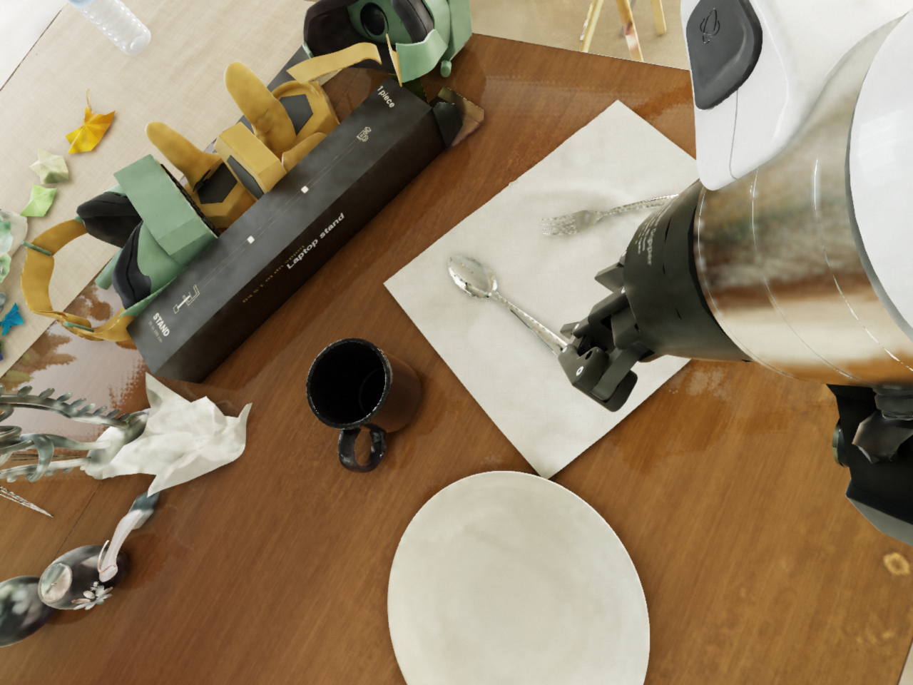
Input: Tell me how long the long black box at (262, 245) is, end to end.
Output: about 50.6 centimeters
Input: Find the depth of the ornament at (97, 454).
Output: about 48.5 centimeters
